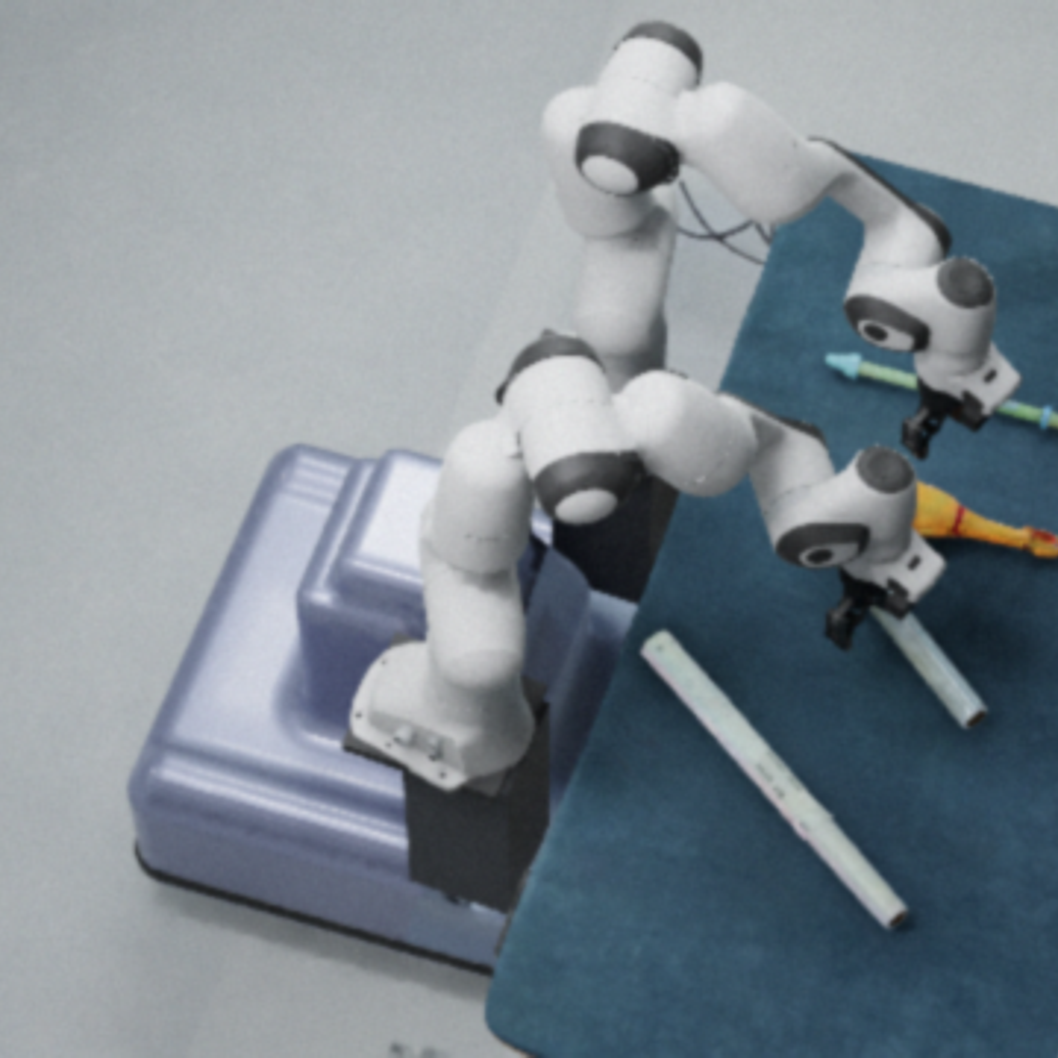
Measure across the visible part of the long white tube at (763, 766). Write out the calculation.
Real size: about 48.6 cm
Opposite edges: (651, 638), (900, 922)
Size in pixels = sqrt((900 - 651)^2 + (922 - 638)^2) = 378 px
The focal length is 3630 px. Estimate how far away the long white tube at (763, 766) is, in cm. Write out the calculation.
Depth = focal length * real size / size in pixels = 3630 * 48.6 / 378 = 466.7 cm
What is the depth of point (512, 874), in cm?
464.9
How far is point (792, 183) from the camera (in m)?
4.157
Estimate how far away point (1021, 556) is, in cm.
467.6
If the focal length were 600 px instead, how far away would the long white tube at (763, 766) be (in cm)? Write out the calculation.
Depth = focal length * real size / size in pixels = 600 * 48.6 / 378 = 77.1 cm
